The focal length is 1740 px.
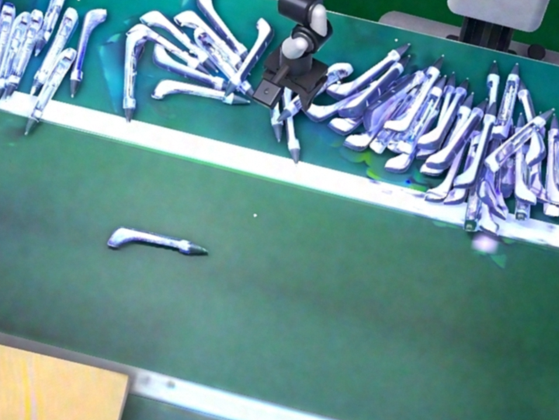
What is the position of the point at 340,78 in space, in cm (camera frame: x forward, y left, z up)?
(326.5, -11.4, 24.6)

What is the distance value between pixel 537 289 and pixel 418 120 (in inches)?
14.97

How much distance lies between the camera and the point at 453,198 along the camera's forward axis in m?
3.183

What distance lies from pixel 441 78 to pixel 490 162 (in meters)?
0.202

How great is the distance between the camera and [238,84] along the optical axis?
323.9 cm

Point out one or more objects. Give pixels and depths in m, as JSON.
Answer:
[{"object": "pen housing", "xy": [508, 151], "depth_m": 3.182}]

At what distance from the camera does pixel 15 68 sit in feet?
10.753

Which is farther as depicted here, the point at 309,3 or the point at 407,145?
the point at 407,145

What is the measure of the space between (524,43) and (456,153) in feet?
2.565

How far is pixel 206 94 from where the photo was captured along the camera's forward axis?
3257mm

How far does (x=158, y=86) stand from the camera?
10.654ft

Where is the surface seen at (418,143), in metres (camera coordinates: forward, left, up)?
(3.186, -0.255, 0.121)

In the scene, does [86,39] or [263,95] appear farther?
[86,39]

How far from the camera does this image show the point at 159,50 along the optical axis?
3.268m

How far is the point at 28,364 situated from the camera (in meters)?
3.068

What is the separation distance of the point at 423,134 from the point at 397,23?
2.371 feet

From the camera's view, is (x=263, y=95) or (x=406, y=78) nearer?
(x=263, y=95)

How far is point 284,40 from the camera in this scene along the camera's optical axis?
3046mm
